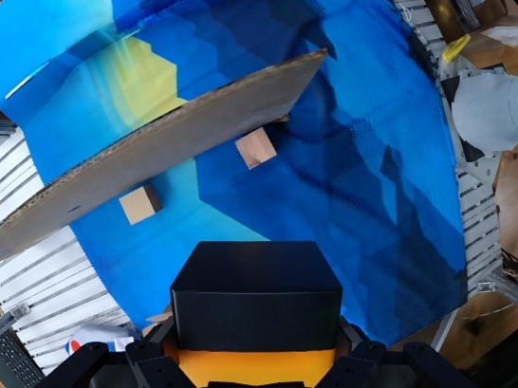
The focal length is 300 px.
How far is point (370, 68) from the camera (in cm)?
47.2
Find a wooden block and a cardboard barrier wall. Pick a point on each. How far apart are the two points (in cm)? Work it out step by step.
Wooden block: at (146, 200), depth ~ 45.8 cm
Cardboard barrier wall: at (239, 107), depth ~ 28.3 cm
Gap in the image plane ~ 17.9 cm
Depth gap = 45.8 - 28.3 = 17.5 cm
Total distance = sqrt(gap in the image plane**2 + depth gap**2) = sqrt(17.9**2 + 17.5**2) = 25.0 cm
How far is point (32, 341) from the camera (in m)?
0.575
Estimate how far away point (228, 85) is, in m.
0.207
